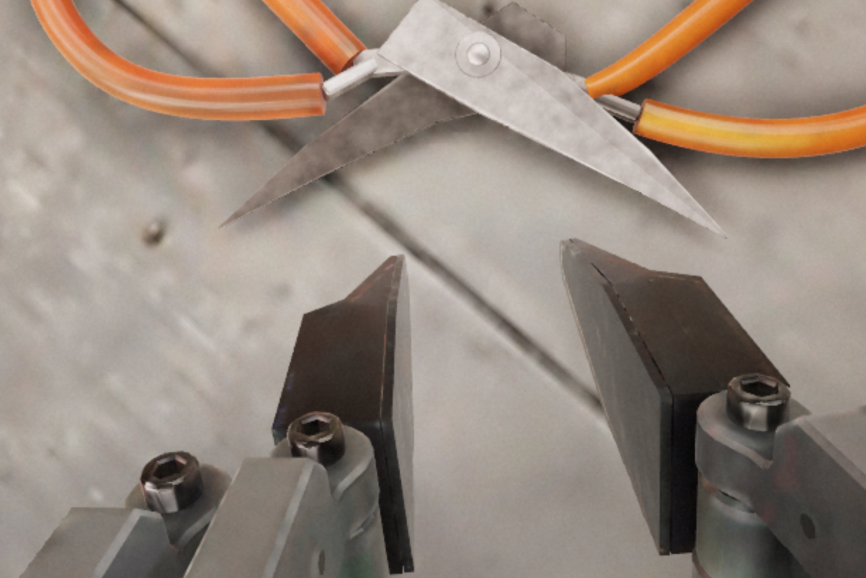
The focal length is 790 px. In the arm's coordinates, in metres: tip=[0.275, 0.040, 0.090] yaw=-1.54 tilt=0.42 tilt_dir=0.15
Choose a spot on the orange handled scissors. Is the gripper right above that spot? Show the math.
Orange handled scissors: at (442, 52)
Going straight down, the gripper lands at: (485, 262)
Error right in the picture ~ -0.004 m
Error up in the picture ~ 0.051 m
Picture right, in the arm's axes = (cos(yaw), sin(yaw)) = (cos(-1.54), sin(-1.54)) = (0.031, -1.000)
Picture up, in the arm's axes = (-sin(yaw), cos(yaw)) = (1.000, 0.031)
Move = error right * picture right + error up * picture up = -0.004 * (0.031, -1.000) + 0.051 * (1.000, 0.031) = (0.051, 0.006) m
Target = tip + move = (0.275, 0.040) + (0.051, 0.006) = (0.326, 0.046) m
Distance to move = sqrt(0.051**2 + 0.006**2) = 0.051 m
Lined up (within 0.02 m)? 0.051 >= 0.02, so no
